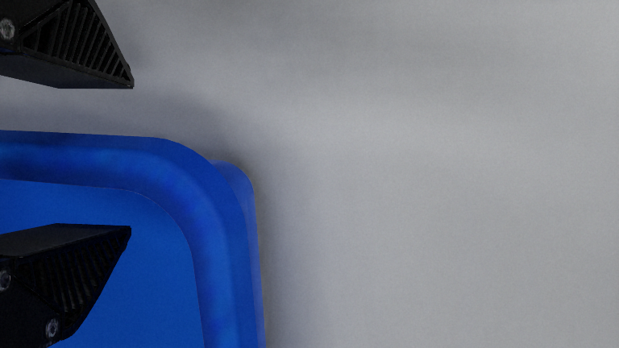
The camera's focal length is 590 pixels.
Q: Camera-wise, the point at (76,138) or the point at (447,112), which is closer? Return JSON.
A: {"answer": "point at (76,138)"}
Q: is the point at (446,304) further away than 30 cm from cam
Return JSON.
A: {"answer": false}
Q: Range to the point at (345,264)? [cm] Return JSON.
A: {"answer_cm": 23.2}
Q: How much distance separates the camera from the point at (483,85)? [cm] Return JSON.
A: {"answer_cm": 19.8}
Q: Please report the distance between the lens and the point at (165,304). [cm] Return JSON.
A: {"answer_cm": 26.0}
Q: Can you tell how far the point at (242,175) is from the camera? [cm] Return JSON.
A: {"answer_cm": 21.7}
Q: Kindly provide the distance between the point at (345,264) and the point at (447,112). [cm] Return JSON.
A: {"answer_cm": 7.2}
